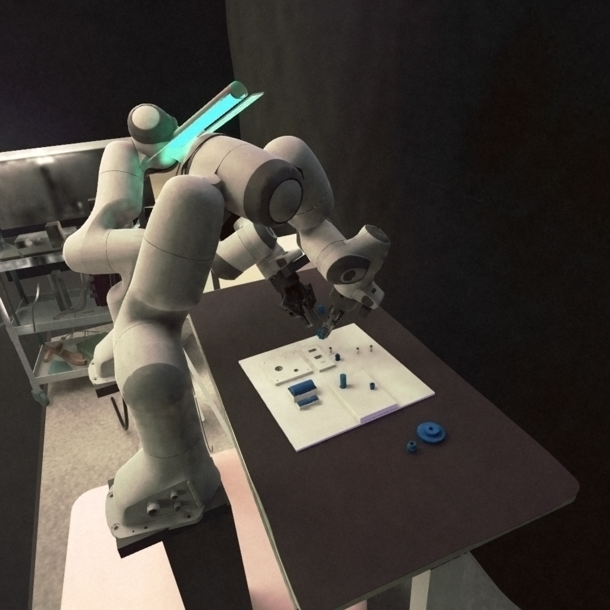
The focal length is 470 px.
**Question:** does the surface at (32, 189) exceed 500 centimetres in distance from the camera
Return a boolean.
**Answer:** False

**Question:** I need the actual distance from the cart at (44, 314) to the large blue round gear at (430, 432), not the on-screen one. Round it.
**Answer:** ~224 centimetres.

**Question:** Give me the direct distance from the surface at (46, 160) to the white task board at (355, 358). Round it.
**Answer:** ~171 centimetres.

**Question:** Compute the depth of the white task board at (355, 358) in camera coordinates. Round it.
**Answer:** ~132 centimetres.

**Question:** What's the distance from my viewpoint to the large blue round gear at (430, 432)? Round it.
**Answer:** ~105 centimetres.

